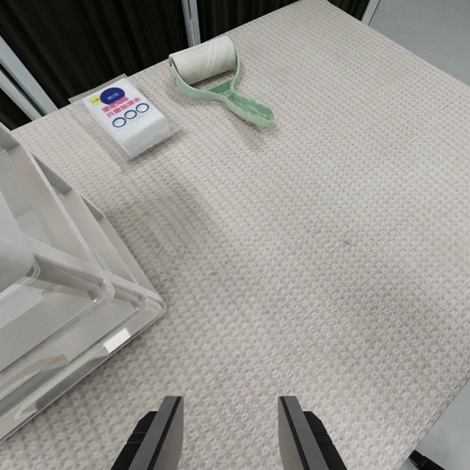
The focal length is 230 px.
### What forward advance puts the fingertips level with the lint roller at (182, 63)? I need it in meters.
0.235

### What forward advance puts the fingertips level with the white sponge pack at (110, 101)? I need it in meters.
0.219

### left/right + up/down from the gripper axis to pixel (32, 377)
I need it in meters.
left by 0.149, then down by 0.026

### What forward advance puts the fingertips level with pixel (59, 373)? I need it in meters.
0.087

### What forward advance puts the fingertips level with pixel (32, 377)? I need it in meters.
0.085

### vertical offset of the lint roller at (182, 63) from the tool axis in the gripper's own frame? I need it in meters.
up by 0.350

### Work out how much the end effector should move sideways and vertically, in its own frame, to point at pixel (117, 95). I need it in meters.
left by 0.167, then up by 0.291

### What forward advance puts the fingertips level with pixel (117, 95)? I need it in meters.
0.222

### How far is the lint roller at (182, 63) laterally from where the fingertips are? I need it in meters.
left by 0.077

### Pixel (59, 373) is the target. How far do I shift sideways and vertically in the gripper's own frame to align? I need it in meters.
left by 0.131, then down by 0.023

